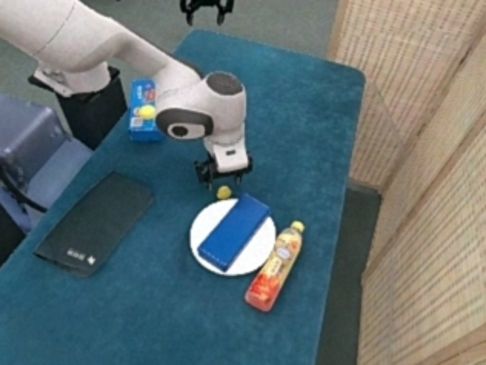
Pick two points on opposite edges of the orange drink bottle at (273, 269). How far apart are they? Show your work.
Real size ~ 19.7 cm
Endpoints: (255, 306), (295, 227)
Apparent size = sqrt((295 - 255)**2 + (306 - 227)**2) = 89 px
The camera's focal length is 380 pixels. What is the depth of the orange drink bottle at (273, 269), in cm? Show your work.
Depth = focal length * real size / apparent size = 380 * 19.7 / 89 = 84.1 cm
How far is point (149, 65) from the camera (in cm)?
76.0
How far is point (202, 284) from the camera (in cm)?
86.5
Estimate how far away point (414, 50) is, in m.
1.405
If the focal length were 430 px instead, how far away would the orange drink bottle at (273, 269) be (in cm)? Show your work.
Depth = focal length * real size / apparent size = 430 * 19.7 / 89 = 95.2 cm
